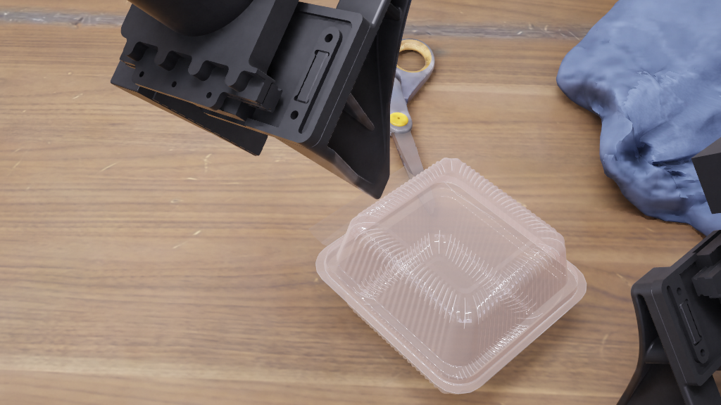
How far away does the clear clamshell container @ (x=460, y=234) sit from the point where this was shot? Answer in centimetres. A rough figure will do.
50 cm
how far away is the surface at (x=612, y=262) from the camera in this shot
Answer in centimetres. A rough figure will do.
60 cm
From this vantage point, how far off is the surface at (x=139, y=290)? Answer in centimetres. A rough figure will do.
57 cm
